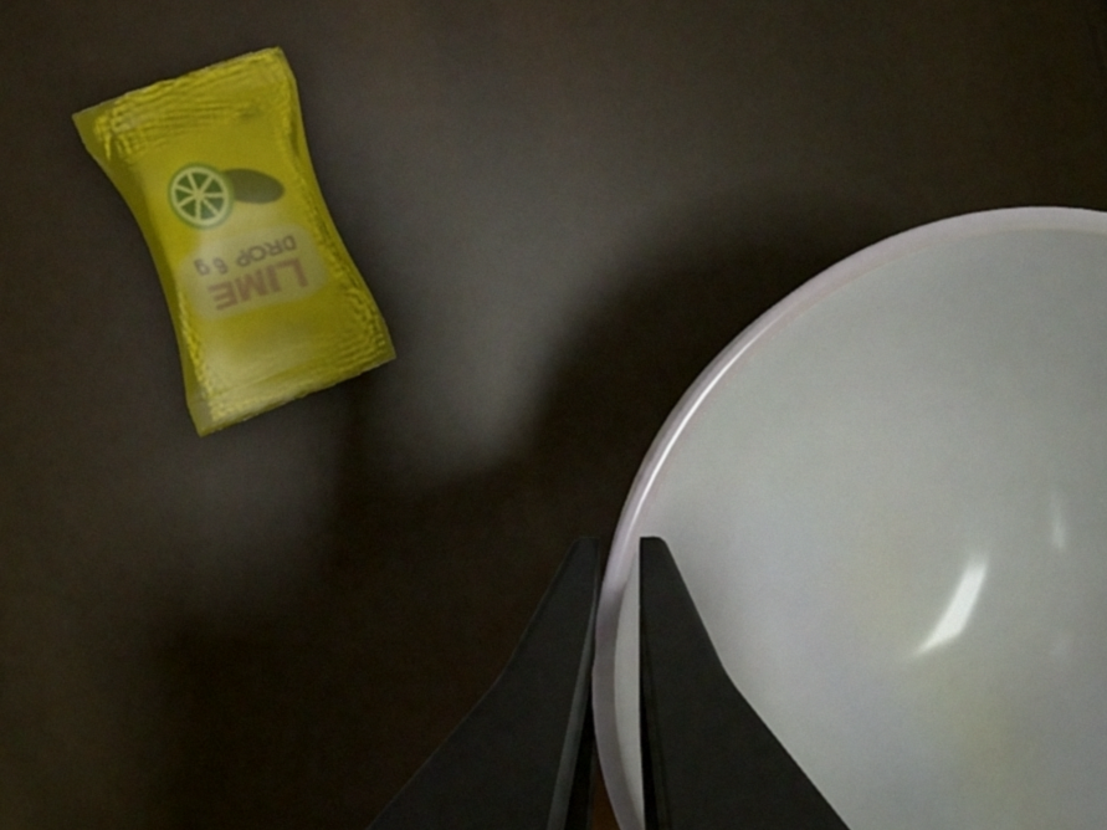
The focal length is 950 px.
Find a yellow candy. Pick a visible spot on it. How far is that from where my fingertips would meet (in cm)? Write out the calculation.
Where the fingertips would meet: at (619, 568), depth ≈ 13.0 cm
Yellow candy: at (229, 201), depth ≈ 16.8 cm
Ahead = object depth - fingertip depth = 16.8 - 13.0 = 3.8 cm
Right of the fingertips ≈ -6.9 cm
Down from the fingertips ≈ -5.8 cm
Distance = √(ahead² + right² + down²) = √(3.8² + (-6.9)² + (-5.8)²) = 9.8 cm
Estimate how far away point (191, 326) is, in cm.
17.0
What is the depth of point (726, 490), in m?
0.17
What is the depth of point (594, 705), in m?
0.12
